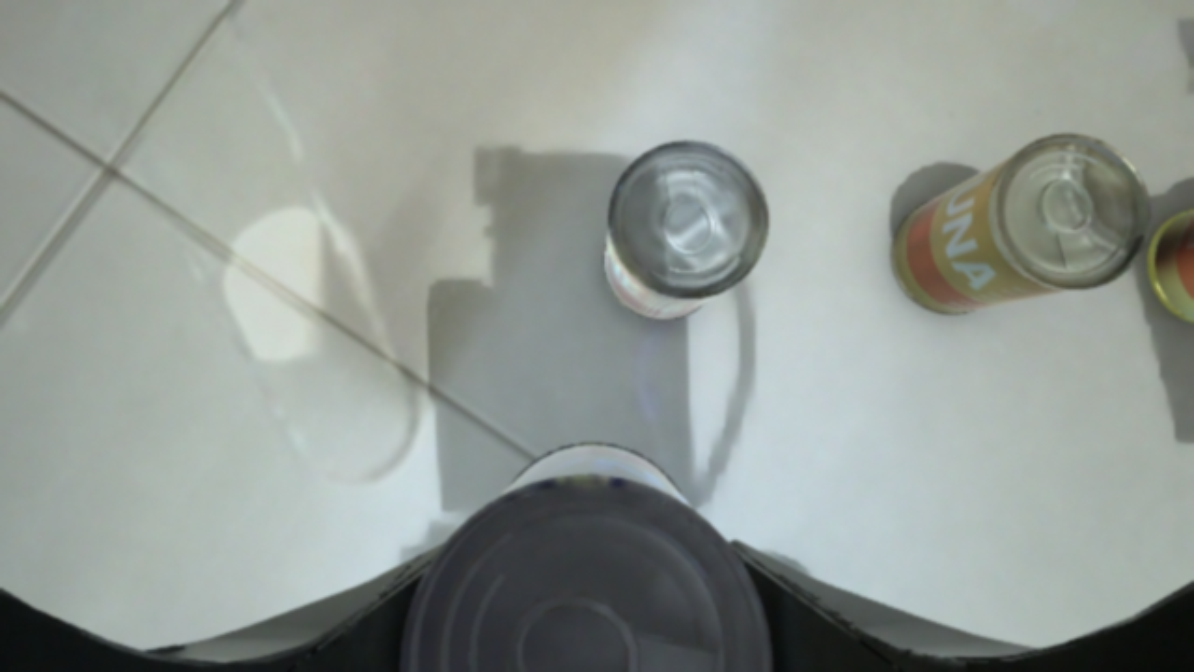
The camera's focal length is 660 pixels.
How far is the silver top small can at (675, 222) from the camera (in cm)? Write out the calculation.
Actual span ≈ 5.3 cm
Endpoints: (634, 160), (722, 292)
Span in the image = √((722 − 634)² + (292 − 160)²) = 159 px
Distance from the camera = focal length × actual span / span in the image = 660 × 5.3 / 159 = 22.0 cm
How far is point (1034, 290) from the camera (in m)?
0.23
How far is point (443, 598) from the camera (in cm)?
9.9
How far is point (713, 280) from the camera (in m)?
0.22
